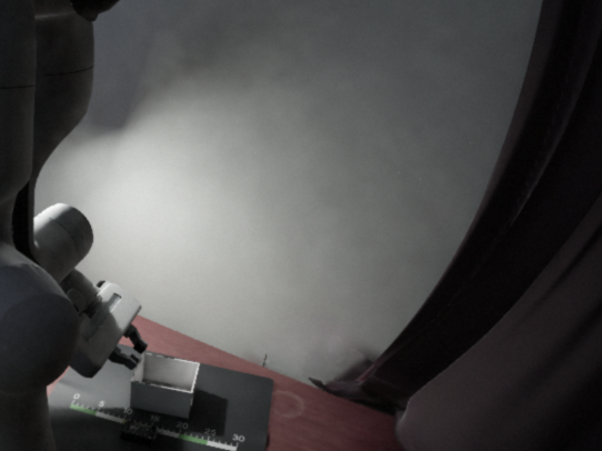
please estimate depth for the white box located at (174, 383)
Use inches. 29.6 inches
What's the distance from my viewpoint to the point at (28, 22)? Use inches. 10.4 inches
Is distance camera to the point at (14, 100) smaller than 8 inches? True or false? false
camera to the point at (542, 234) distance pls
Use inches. 26.4 inches
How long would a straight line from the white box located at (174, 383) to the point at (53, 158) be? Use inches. 24.8 inches
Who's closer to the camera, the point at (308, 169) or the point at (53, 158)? the point at (308, 169)
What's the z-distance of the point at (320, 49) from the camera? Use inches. 28.4 inches
